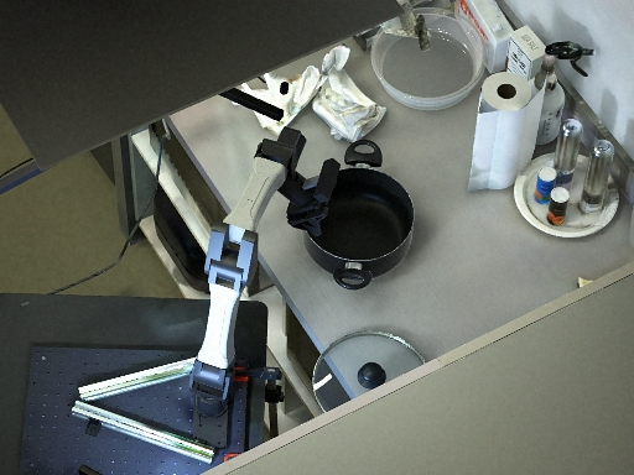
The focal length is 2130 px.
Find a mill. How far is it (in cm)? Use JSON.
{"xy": [567, 163], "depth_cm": 466.5}
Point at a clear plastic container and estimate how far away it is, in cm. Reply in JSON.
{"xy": [426, 79], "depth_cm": 491.1}
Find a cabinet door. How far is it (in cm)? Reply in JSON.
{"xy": [502, 334], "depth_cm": 306.0}
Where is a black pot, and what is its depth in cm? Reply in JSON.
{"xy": [374, 217], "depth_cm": 470.9}
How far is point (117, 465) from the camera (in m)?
4.367
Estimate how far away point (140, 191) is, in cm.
555.7
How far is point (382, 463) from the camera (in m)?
2.939
